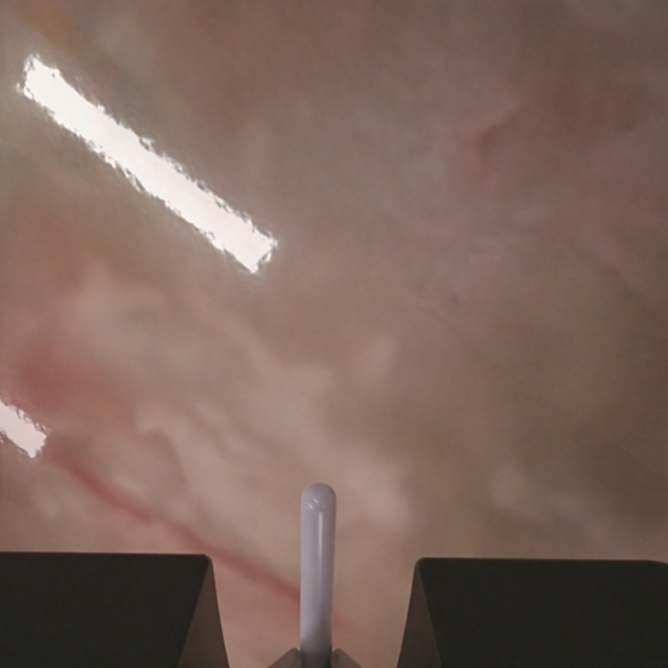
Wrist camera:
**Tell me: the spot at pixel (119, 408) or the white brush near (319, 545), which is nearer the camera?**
The white brush near (319, 545), I think.

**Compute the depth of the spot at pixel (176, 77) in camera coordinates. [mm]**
I'd estimate 162 millimeters.

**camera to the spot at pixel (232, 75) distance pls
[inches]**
It's about 6.2 inches away.

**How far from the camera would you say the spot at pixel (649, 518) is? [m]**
The camera is 0.170 meters from the spot at pixel (649, 518).

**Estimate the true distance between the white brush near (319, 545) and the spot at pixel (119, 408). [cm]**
About 10.1 centimeters.

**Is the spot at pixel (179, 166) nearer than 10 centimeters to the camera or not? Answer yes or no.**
No.

